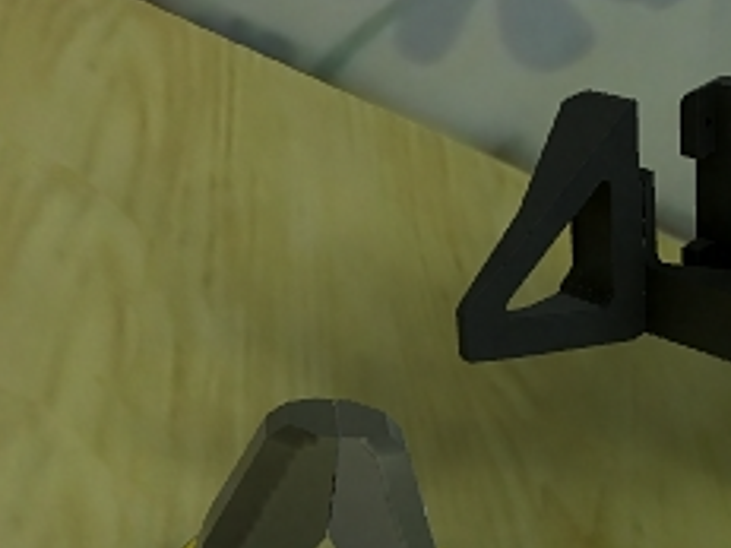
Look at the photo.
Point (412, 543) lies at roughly 3.6 in from the camera.
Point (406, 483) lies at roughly 3.6 in from the camera.
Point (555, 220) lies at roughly 13.9 in from the camera.
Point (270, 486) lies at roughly 3.5 in from the camera.
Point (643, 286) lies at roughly 15.5 in from the camera.
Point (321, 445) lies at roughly 3.5 in from the camera.
